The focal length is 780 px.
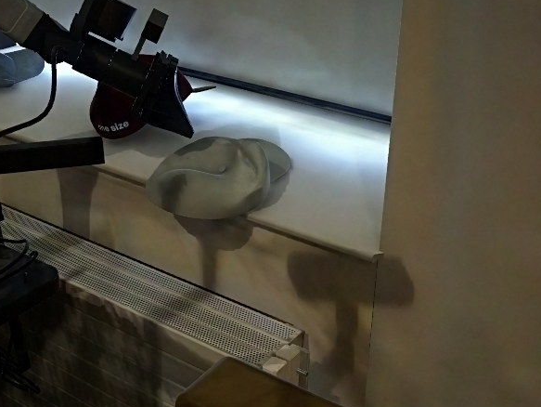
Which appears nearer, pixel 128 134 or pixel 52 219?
pixel 128 134

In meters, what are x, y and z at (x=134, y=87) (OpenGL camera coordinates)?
(-0.201, 0.171, -1.152)

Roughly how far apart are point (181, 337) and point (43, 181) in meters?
0.474

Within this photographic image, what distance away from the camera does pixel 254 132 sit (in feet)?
4.764

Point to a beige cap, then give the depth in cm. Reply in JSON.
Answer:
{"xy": [199, 191], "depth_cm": 113.1}

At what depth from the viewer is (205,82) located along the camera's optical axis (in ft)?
5.654

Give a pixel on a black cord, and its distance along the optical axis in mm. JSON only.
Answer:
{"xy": [21, 269], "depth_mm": 1050}

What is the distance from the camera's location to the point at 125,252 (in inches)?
54.51

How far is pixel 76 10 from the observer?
179.1 centimetres

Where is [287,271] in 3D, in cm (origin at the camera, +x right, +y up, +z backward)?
(2.5, -10.2, -117.1)

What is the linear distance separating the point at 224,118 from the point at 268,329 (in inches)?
19.52

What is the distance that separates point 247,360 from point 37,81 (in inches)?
35.79

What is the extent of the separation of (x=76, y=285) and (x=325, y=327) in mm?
422

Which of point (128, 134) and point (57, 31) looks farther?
point (128, 134)

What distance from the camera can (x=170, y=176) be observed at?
1.175 metres

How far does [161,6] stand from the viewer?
163.4cm

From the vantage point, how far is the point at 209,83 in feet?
5.636

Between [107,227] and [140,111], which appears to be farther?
[107,227]

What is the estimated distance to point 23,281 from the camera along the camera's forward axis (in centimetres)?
104.6
